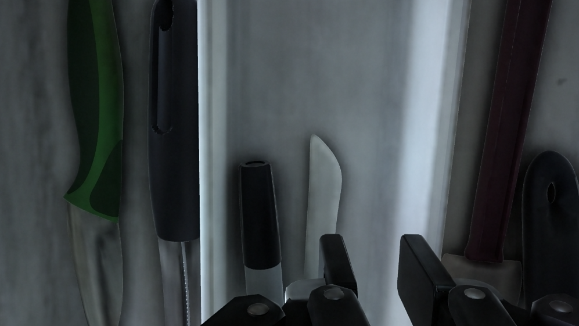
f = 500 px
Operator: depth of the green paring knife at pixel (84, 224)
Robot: roughly 9.6 in
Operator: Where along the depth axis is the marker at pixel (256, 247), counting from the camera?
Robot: roughly 9.4 in
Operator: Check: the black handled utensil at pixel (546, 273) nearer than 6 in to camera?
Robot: no
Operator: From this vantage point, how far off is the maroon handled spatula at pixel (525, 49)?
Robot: roughly 9.1 in
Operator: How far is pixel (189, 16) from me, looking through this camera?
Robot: roughly 8.1 in
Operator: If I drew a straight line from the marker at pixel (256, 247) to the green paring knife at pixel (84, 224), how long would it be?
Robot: roughly 3.4 in
